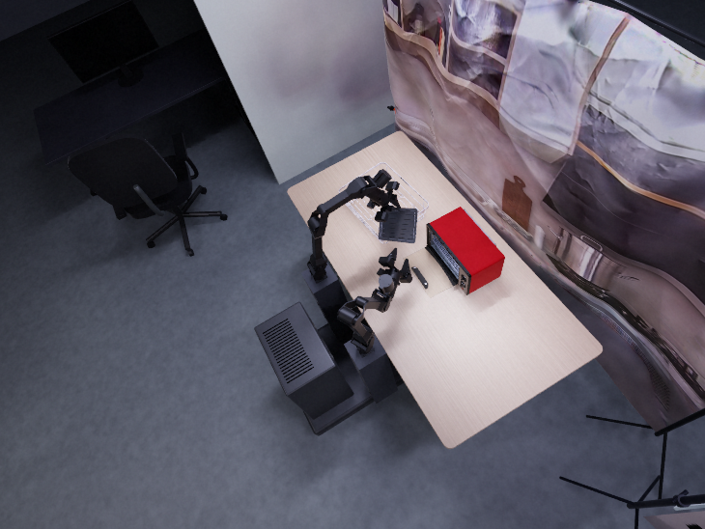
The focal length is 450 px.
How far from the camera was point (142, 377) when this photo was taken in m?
2.929

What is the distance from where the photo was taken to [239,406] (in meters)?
2.722

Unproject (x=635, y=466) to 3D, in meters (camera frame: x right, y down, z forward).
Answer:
(1.390, 0.992, 2.234)

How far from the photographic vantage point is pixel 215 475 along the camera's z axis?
254.4cm

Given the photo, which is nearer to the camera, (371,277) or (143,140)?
(371,277)

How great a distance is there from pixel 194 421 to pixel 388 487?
3.973 ft

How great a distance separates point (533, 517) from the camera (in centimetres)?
219.8

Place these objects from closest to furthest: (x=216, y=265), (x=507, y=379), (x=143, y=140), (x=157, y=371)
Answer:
(x=507, y=379), (x=143, y=140), (x=157, y=371), (x=216, y=265)

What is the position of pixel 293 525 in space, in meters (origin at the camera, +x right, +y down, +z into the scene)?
(-0.308, 1.353, 2.353)

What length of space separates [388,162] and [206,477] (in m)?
2.038

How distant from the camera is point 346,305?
1.706m

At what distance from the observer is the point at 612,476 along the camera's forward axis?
7.315ft

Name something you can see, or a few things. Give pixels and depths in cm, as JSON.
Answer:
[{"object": "red oven", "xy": [458, 223], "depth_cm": 201.5}, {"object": "baking tray", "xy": [400, 221], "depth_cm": 202.4}]

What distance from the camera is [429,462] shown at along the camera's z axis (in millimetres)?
2396

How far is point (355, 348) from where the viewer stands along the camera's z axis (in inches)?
78.92

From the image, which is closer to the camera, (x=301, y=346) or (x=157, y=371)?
(x=301, y=346)

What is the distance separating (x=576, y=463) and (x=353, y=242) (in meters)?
1.572

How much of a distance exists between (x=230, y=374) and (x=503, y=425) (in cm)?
163.4
